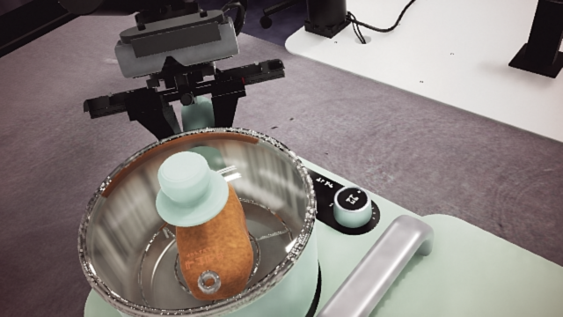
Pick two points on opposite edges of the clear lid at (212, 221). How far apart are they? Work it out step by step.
Actual span: about 15.9 cm
Edge pixels: (80, 221), (314, 221)
Span in the image = 314 - 80 = 234 px
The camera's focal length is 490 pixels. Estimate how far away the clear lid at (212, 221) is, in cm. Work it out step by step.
Distance = focal length * actual span / span in the image = 490 * 15.9 / 234 = 33.3 cm
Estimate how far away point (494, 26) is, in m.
0.729
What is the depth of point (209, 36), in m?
0.344
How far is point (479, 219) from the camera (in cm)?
48.7
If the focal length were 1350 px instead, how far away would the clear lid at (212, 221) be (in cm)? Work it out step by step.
Distance = focal length * actual span / span in the image = 1350 * 15.9 / 234 = 91.7 cm
